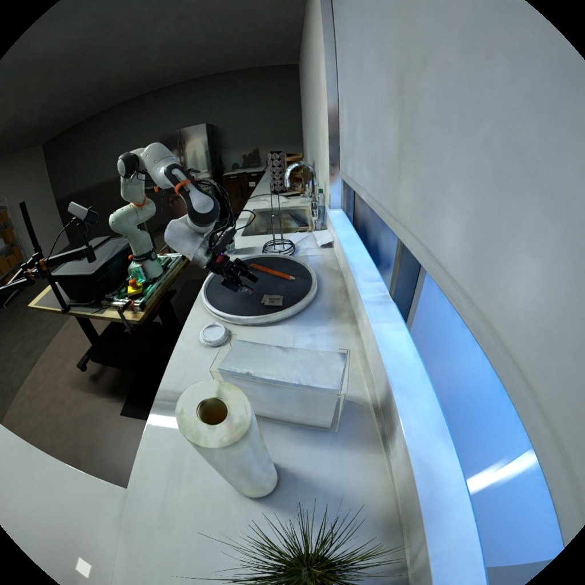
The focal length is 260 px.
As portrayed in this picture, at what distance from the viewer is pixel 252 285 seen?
38.50 inches

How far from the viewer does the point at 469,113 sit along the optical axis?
24.3 cm

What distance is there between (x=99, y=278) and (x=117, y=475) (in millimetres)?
1170

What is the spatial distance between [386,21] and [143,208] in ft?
3.84

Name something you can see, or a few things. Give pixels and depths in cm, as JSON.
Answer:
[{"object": "white cup lid", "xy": [217, 333], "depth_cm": 76.7}, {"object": "kitchen roll", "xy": [218, 441], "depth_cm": 24.7}]

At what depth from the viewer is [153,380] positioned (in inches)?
64.44

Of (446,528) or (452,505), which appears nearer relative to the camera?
(446,528)

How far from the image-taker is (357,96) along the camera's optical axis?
0.75 metres

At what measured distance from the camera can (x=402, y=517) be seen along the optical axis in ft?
1.08

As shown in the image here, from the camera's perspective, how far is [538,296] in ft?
0.61

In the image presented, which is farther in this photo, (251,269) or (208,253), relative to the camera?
(251,269)

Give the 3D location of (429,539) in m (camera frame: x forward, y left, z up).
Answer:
(0.225, -0.212, -0.383)

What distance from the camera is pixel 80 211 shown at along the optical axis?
43.5cm

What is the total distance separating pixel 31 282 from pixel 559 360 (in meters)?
1.18

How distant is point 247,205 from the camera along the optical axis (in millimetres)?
2005

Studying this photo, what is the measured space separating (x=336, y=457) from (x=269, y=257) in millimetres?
890

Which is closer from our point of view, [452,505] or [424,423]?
[452,505]

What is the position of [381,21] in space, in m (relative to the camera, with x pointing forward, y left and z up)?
(0.379, -0.236, 0.721)
